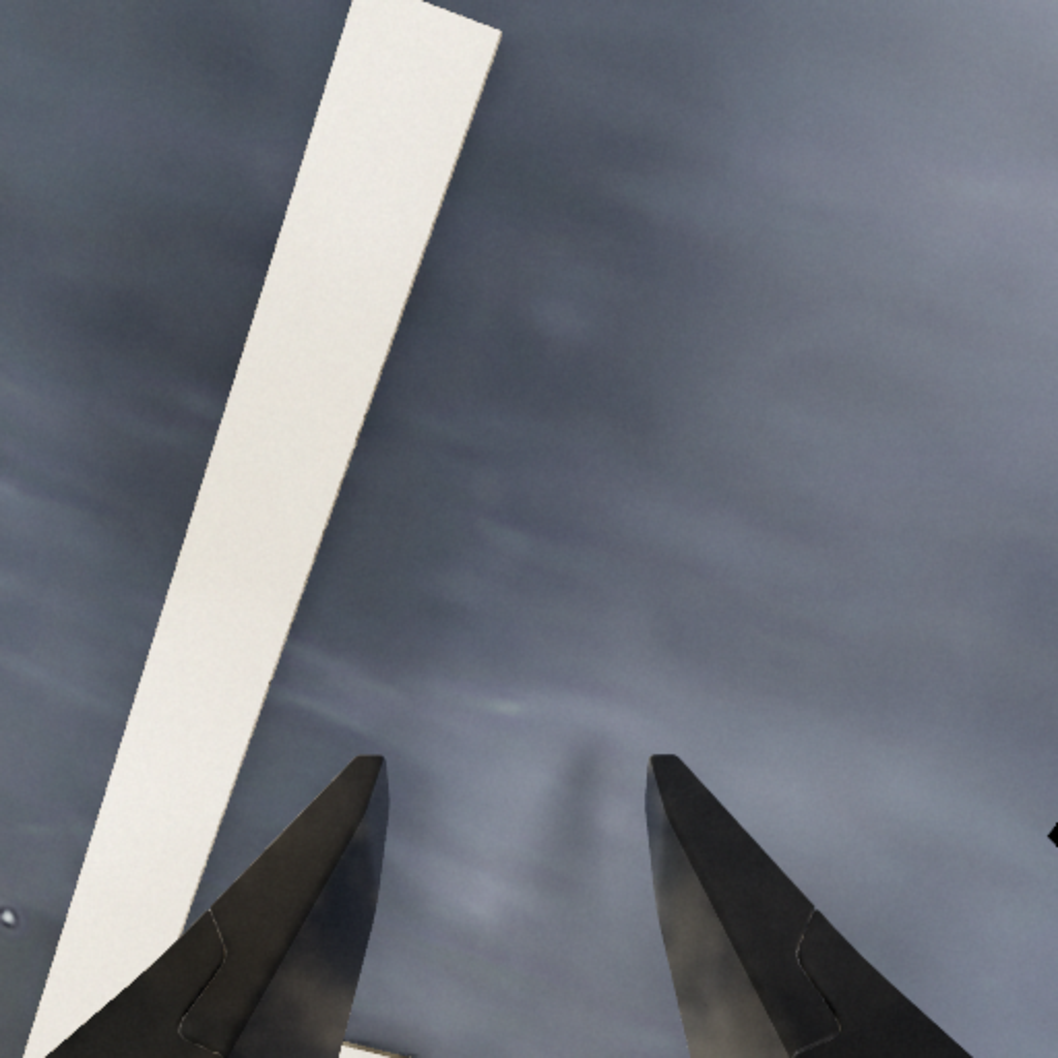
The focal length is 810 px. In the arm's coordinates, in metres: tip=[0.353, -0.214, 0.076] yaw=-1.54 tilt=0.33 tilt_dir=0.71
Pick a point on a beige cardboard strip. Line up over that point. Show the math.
Beige cardboard strip: at (403, 162)
Where the gripper would land: (555, 699)
Gap right in the picture ~ -0.027 m
Gap up in the picture ~ 0.097 m
Picture right, in the arm's axes = (cos(yaw), sin(yaw)) = (cos(-1.54), sin(-1.54)) = (0.031, -1.000)
Picture up, in the arm's axes = (-sin(yaw), cos(yaw)) = (1.000, 0.031)
Move = gap right * picture right + gap up * picture up = -0.027 * (0.031, -1.000) + 0.097 * (1.000, 0.031) = (0.096, 0.030) m
Goal = tip + move = (0.353, -0.214) + (0.096, 0.030) = (0.449, -0.184) m
Distance to move = sqrt(0.096**2 + 0.030**2) = 0.101 m
Lined up before moving (within 0.02 m)? 0.101 >= 0.02, so no
